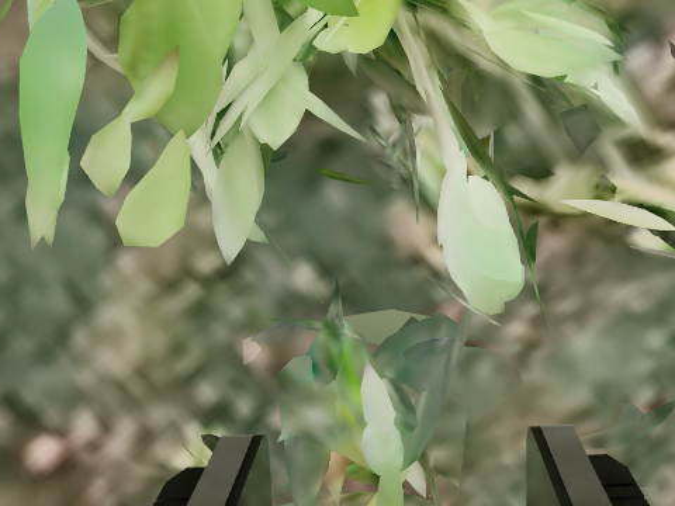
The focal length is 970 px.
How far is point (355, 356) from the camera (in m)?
0.18
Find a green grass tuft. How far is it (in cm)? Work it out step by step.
Location: (419, 397)
Edges: (278, 391), (515, 391)
Size in the image = 515 - 278 = 237 px
True size: about 4.5 cm
Depth = focal length * true size / size in the image = 970 * 4.5 / 237 = 18.4 cm
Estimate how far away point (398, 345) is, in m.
0.17
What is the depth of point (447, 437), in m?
0.19
